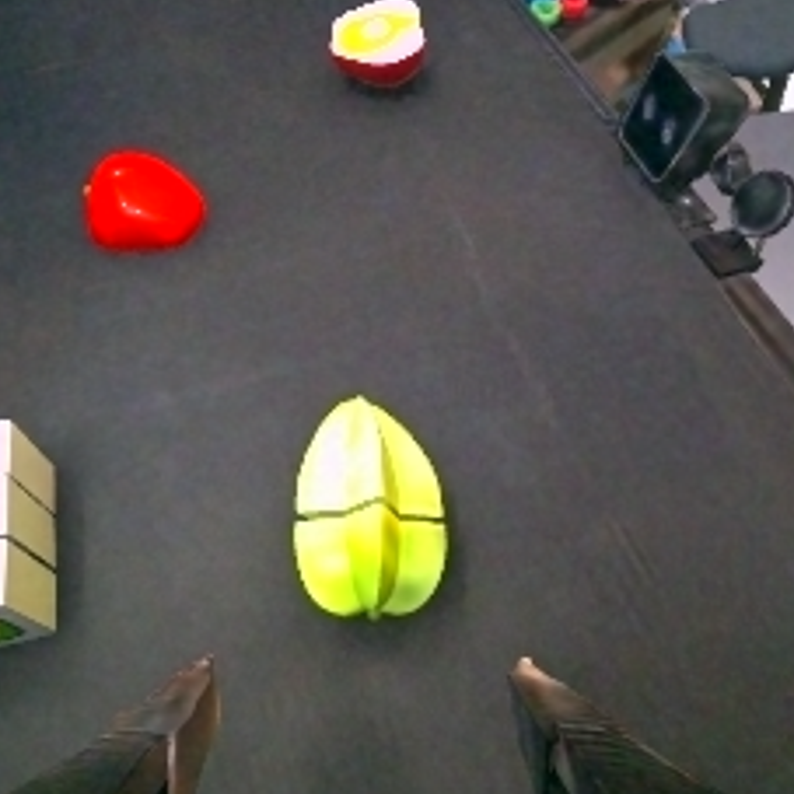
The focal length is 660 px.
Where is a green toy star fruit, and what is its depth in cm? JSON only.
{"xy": [358, 564], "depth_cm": 20.3}
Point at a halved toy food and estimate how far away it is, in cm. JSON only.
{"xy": [362, 33], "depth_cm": 36.2}
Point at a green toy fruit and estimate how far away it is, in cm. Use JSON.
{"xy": [358, 459], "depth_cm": 21.8}
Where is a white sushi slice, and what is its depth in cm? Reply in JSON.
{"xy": [12, 508], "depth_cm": 21.4}
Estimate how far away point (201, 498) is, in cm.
25.2
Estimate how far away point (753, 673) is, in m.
0.216
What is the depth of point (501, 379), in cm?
27.6
